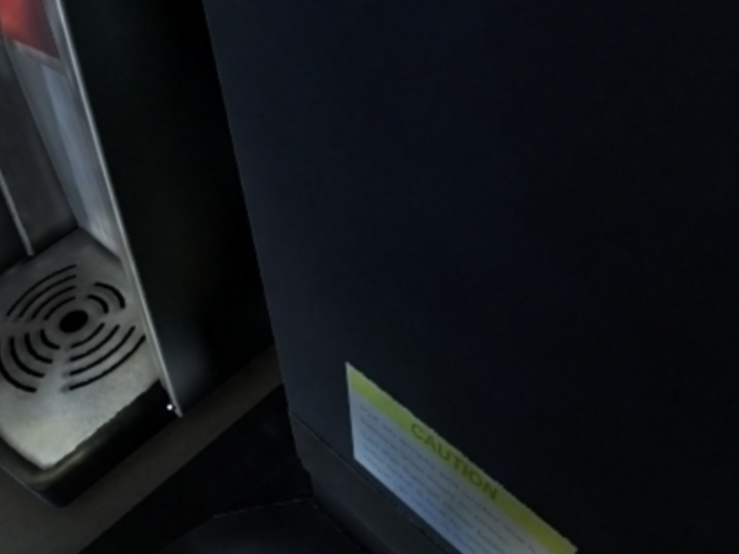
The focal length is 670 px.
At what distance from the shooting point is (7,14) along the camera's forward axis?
8.68 inches

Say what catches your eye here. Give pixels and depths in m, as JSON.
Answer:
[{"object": "dispenser drip tray", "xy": [27, 380], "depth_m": 0.312}]

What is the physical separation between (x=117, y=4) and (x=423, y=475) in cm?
17.1

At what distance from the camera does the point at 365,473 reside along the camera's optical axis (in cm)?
21.1

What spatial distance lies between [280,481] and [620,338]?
0.655ft

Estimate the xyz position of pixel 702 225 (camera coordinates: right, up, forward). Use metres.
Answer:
(0.041, 0.007, 0.075)

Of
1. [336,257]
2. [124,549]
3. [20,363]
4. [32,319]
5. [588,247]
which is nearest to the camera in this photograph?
[588,247]

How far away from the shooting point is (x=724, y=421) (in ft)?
0.285

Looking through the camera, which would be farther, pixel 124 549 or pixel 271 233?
pixel 124 549

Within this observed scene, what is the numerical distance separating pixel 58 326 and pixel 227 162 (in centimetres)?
15.6

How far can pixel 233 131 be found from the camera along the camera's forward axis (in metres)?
0.149

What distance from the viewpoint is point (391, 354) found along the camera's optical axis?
154 millimetres

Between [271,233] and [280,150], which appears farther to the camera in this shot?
[271,233]

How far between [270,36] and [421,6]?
0.128ft

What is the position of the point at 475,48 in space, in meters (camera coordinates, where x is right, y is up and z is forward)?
(0.015, 0.031, 0.087)

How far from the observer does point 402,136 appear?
0.109 metres

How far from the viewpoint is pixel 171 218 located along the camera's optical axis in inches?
9.94

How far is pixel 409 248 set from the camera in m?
0.126
